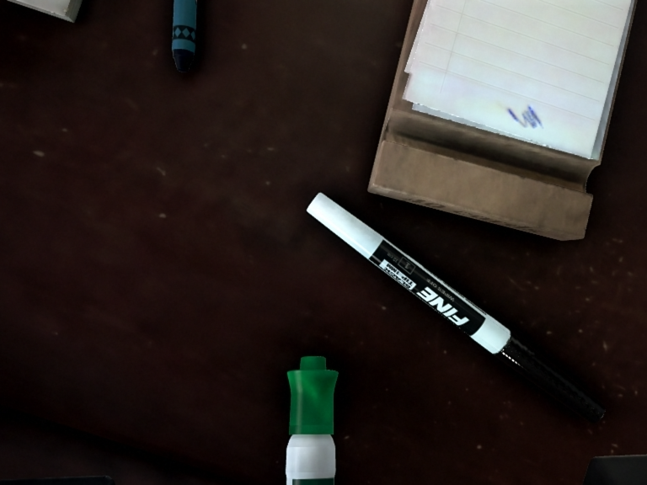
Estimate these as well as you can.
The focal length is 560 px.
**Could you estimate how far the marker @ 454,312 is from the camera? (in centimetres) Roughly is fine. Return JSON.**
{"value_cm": 20}

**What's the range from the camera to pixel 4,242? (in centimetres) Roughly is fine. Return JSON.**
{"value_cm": 21}

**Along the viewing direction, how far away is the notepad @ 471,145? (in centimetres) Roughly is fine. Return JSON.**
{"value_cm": 21}

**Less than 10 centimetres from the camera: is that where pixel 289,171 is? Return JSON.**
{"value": false}

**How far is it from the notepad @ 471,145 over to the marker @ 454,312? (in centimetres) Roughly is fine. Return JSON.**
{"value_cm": 6}

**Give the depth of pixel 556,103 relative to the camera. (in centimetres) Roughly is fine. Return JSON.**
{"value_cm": 19}

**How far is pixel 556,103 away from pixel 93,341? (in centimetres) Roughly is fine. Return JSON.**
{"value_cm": 19}

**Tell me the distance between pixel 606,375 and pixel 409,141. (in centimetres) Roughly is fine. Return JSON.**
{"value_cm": 12}

